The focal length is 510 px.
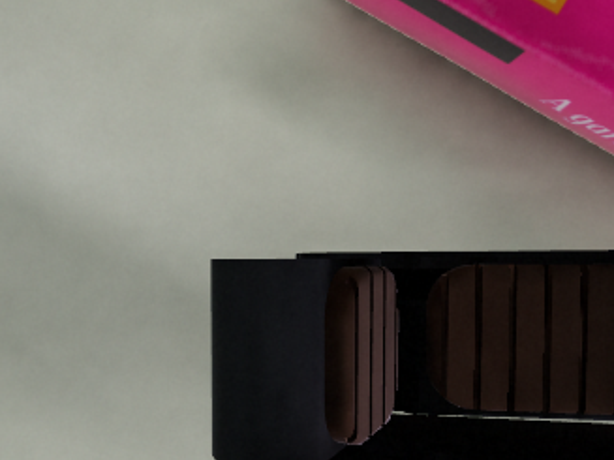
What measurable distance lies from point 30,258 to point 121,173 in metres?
0.04

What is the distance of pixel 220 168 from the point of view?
18.3 centimetres

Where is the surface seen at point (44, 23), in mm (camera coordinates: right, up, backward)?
(-94, 74, -175)

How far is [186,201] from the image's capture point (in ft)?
0.59

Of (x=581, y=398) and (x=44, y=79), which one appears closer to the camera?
(x=581, y=398)

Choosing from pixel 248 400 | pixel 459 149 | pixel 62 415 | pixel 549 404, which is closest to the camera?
pixel 248 400

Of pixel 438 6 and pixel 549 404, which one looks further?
pixel 438 6

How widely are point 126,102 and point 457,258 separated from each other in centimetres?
14.6

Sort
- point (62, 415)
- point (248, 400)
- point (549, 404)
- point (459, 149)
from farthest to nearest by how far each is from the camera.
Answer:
1. point (459, 149)
2. point (62, 415)
3. point (549, 404)
4. point (248, 400)

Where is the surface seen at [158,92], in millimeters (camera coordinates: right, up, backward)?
(-54, 49, -181)

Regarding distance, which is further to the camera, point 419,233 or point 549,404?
point 419,233

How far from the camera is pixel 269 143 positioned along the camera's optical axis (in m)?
0.19

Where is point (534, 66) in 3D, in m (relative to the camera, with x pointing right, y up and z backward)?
(0.066, 0.048, -0.178)

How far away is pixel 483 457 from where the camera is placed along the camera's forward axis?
0.07 m

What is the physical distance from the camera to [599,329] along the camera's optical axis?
6.6 centimetres

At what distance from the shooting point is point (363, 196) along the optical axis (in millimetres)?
192

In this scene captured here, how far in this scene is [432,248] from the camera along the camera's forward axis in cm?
19.5

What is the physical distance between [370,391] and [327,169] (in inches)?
5.60

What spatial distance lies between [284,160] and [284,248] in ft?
0.10

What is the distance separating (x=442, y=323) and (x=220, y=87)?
14.2 centimetres

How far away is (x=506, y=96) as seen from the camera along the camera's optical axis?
7.95 inches

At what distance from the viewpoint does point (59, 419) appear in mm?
168

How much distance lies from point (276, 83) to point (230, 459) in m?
0.16
